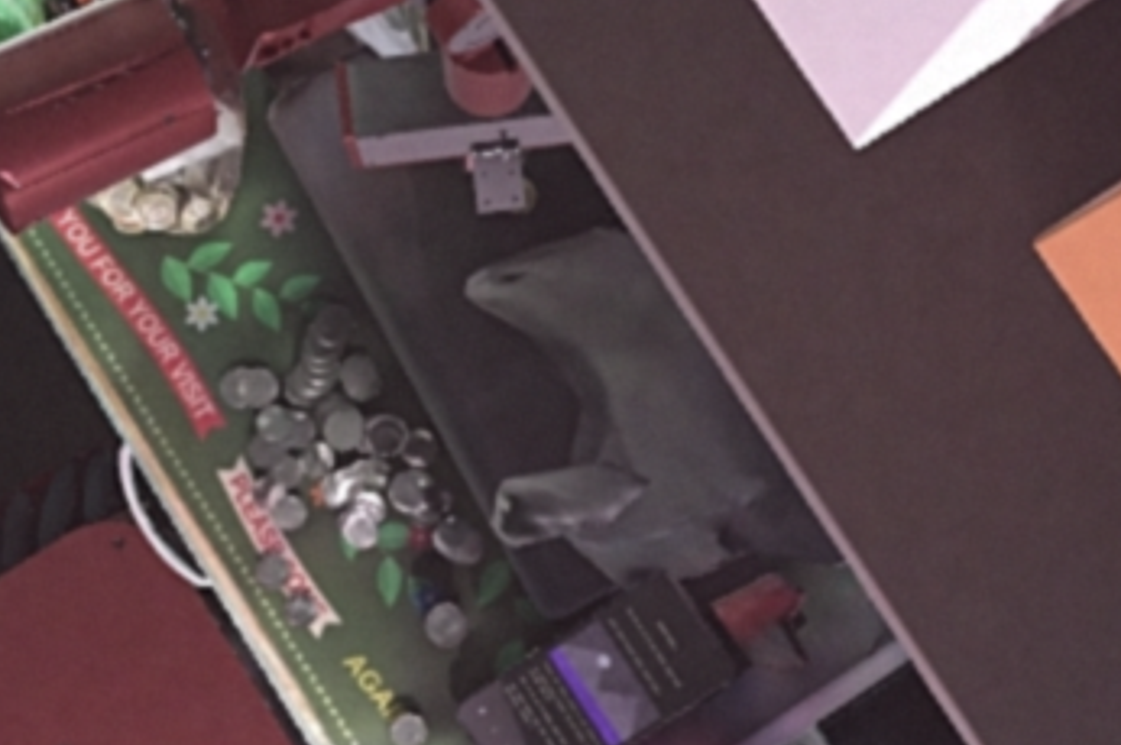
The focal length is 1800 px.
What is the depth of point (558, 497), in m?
1.025
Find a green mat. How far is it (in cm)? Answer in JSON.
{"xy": [186, 319], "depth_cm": 115.3}
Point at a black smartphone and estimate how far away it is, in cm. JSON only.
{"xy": [558, 743], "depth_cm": 110.3}
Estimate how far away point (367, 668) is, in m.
1.125
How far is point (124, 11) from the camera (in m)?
0.738
